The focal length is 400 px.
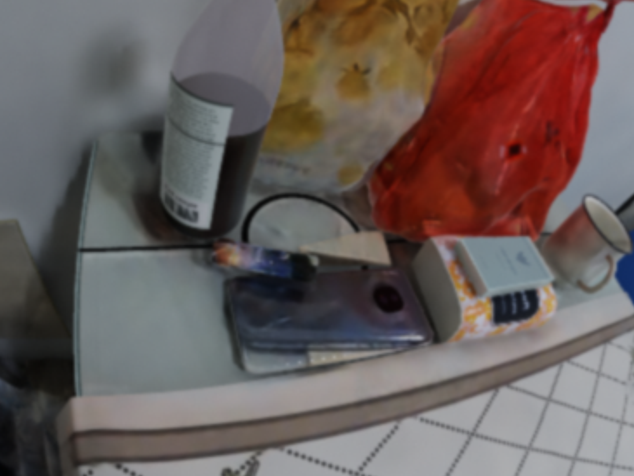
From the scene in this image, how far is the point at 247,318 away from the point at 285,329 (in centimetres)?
2.9

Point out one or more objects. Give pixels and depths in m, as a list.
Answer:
- lighter (299, 271): 0.308 m
- plastic bottle (214, 145): 0.244 m
- smartphone (329, 310): 0.307 m
- small pale box (487, 277): 0.310 m
- red plastic bag (497, 139): 0.335 m
- white enamel mug (570, 254): 0.413 m

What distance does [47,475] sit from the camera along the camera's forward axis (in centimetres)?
53.6

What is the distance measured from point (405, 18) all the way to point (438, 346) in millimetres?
272

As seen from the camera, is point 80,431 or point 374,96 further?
point 374,96

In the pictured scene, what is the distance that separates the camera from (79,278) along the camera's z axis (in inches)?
10.54

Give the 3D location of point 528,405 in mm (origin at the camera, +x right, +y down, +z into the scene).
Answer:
(192, 159, 312)

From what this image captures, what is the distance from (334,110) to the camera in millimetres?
322

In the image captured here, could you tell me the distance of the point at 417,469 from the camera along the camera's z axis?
9.93 inches

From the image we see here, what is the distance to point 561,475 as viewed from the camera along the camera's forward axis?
26.9 centimetres

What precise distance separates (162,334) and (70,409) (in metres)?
0.087

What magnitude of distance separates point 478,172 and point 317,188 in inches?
6.29

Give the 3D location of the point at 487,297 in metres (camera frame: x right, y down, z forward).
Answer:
(0.144, 0.052, 0.316)

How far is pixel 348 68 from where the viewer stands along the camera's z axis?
0.295 meters

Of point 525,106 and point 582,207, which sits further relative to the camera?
point 582,207

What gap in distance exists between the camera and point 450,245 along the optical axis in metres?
0.343

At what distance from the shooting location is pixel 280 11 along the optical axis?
0.877 ft

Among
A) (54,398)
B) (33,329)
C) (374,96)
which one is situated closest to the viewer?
(374,96)
